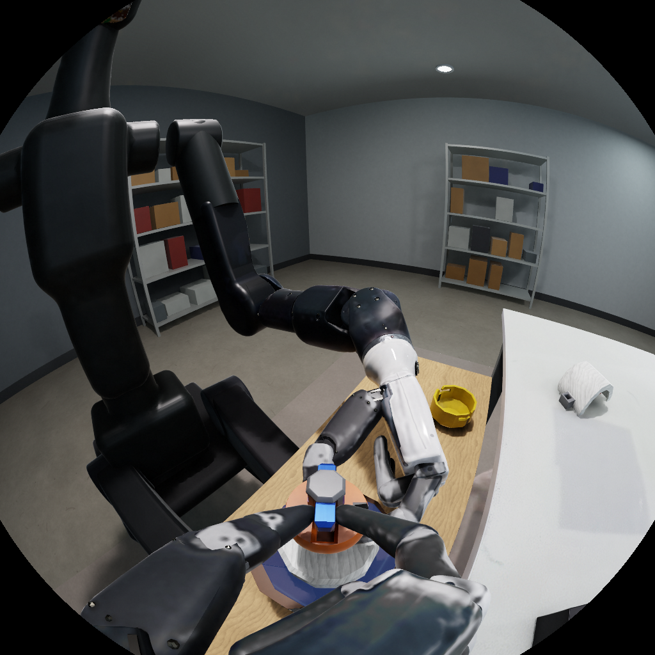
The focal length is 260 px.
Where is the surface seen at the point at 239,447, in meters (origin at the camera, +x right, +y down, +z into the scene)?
(-0.195, 0.266, 0.517)

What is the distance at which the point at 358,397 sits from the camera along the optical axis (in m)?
0.202

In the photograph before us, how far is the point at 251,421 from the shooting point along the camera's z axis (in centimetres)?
51.7

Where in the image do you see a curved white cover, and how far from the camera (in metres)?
(583,373), 0.235 metres

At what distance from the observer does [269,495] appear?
272 millimetres

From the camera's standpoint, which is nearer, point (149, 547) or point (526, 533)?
point (526, 533)

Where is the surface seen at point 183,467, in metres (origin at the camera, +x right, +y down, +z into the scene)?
(-0.336, 0.325, 0.485)

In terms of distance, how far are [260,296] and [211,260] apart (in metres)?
0.104

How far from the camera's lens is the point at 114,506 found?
0.275 m

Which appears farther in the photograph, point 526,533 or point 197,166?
point 197,166

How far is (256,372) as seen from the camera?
161.6 cm

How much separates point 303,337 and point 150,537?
0.416 metres

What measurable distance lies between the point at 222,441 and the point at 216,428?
53 mm

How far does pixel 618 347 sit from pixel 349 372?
1.394 m

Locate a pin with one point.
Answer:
[325, 520]

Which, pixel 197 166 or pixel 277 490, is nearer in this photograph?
pixel 277 490

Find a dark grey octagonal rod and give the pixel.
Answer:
(331, 483)

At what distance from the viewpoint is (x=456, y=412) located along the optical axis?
38.0 cm

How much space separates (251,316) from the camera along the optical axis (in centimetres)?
38.4

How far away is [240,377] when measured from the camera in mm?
1572

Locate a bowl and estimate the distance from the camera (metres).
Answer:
(463, 409), 0.377 metres
